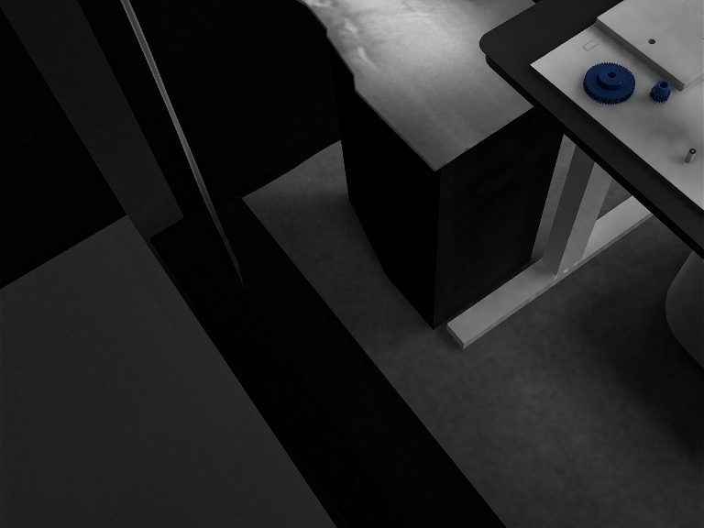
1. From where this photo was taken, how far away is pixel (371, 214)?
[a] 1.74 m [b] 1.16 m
a
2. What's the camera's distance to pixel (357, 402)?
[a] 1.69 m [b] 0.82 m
a
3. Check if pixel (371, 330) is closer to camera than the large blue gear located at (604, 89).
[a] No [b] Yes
a
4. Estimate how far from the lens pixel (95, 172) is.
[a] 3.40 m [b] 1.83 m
b
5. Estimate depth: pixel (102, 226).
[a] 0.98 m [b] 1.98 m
b
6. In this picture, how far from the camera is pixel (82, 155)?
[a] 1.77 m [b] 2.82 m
a
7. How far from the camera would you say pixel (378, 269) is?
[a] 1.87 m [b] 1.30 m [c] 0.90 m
a
